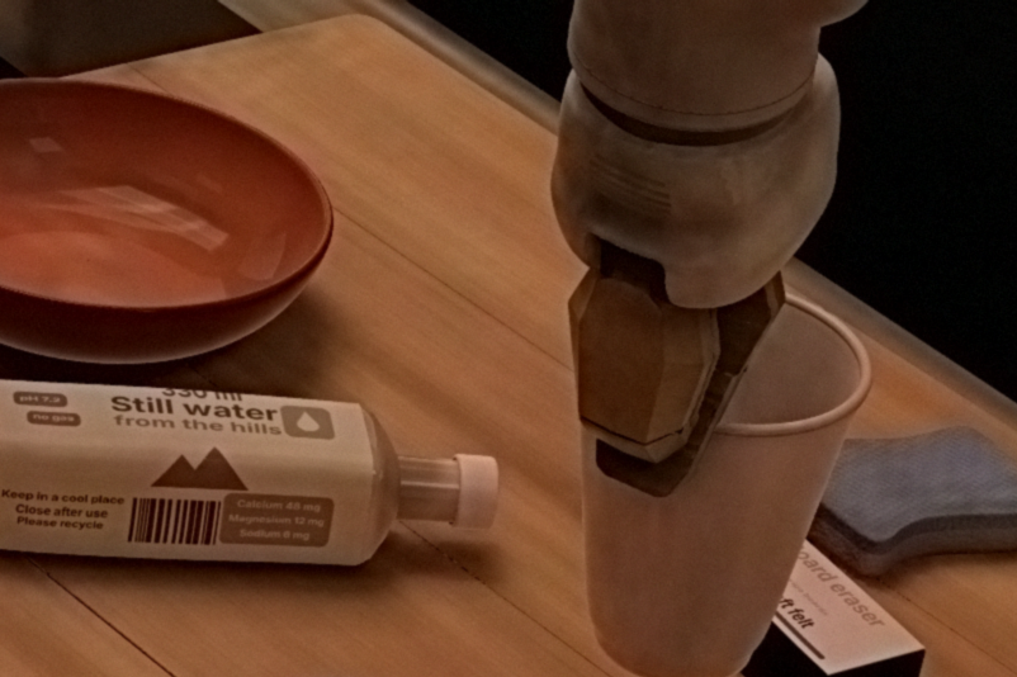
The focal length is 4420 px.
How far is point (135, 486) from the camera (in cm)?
172.5
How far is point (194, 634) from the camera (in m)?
1.71
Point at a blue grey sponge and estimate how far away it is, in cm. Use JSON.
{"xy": [951, 474], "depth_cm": 187.7}
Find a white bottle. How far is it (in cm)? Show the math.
Position in the image: (206, 444)
Endpoints: (208, 560), (218, 391)
Apparent size = sqrt((218 - 208)**2 + (560 - 391)**2) = 169 px
Real size ~ 6.9 cm
Distance = focal length * real size / apparent size = 4420 * 6.9 / 169 = 180.5 cm
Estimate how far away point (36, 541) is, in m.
1.73
